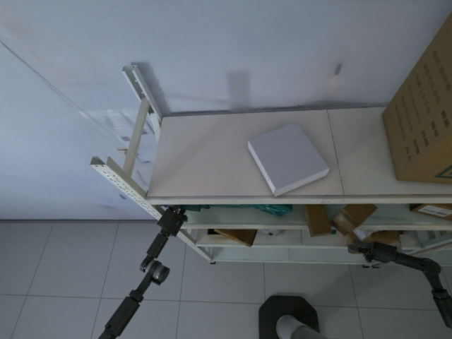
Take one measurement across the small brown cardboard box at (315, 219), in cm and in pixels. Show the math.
Actual span ≈ 9.6 cm
Edges: (306, 222), (327, 217)
Span in the image = √((327 − 306)² + (222 − 217)²) = 22 px
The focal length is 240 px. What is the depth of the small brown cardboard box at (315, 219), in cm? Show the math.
Depth = focal length × actual span ÷ span in the image = 240 × 9.6 ÷ 22 = 104.7 cm
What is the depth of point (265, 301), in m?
2.193
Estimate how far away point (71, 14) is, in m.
0.726
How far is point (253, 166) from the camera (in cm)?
91.0
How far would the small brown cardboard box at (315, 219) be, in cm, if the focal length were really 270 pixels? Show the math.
Depth = focal length × actual span ÷ span in the image = 270 × 9.6 ÷ 22 = 117.8 cm
